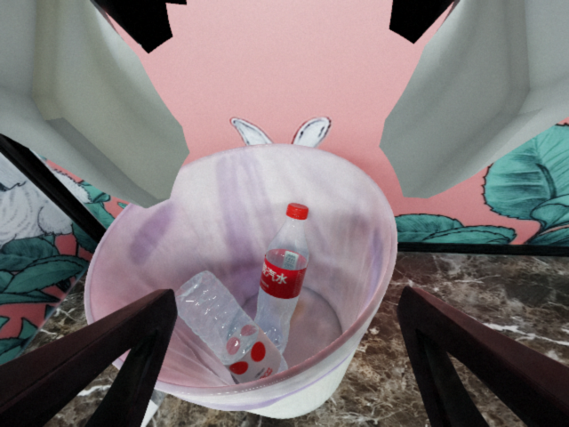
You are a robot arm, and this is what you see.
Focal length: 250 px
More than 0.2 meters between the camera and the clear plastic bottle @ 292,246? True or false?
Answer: True.
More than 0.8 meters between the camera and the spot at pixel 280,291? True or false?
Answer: False.
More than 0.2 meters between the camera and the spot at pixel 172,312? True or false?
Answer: False.
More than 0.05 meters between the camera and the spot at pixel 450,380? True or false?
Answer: True.
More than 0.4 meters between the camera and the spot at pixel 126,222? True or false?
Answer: False.
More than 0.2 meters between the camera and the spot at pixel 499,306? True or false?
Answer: True.
